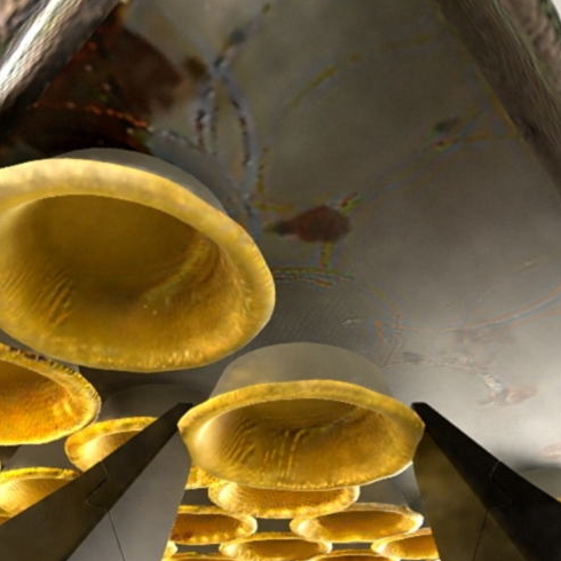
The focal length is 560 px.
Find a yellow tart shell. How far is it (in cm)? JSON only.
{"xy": [277, 394], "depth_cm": 12.1}
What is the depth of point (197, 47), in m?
0.094
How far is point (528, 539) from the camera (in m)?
0.093
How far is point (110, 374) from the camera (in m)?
0.184
